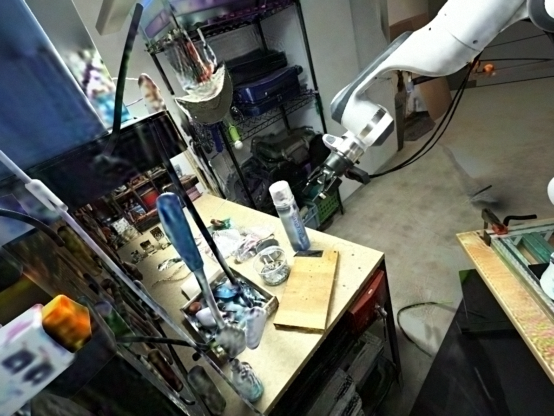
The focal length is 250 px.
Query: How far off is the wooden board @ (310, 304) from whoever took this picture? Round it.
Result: 67 centimetres
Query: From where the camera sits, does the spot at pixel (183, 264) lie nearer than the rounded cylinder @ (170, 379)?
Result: No
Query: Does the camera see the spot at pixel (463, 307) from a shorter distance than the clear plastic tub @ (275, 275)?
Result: No
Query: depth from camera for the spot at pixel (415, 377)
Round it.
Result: 123 centimetres
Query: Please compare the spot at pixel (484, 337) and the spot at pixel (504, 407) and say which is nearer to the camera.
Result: The spot at pixel (504, 407)
